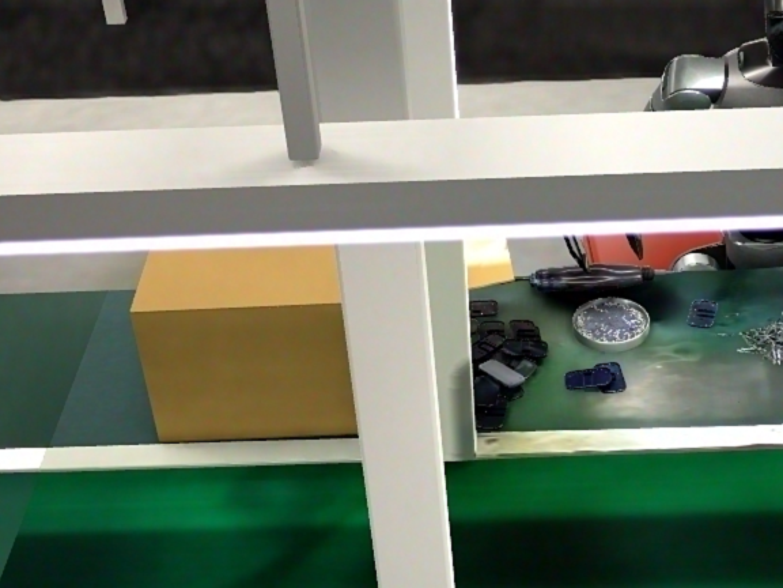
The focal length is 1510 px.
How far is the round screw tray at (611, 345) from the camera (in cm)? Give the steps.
True span ≈ 12.0 cm
Edge pixels: (572, 325), (649, 325)
Span in the image = 649 - 572 = 77 px
Depth = focal length * true span / span in the image = 1510 * 12.0 / 77 = 235.3 cm
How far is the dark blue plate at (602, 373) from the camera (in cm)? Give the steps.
True span ≈ 6.9 cm
Edge pixels: (564, 381), (610, 375)
Span in the image = sqrt((610 - 564)^2 + (381 - 375)^2) = 46 px
Depth = focal length * true span / span in the image = 1510 * 6.9 / 46 = 226.5 cm
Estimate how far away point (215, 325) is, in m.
2.061
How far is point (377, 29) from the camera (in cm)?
126.5
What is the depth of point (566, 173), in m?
0.959
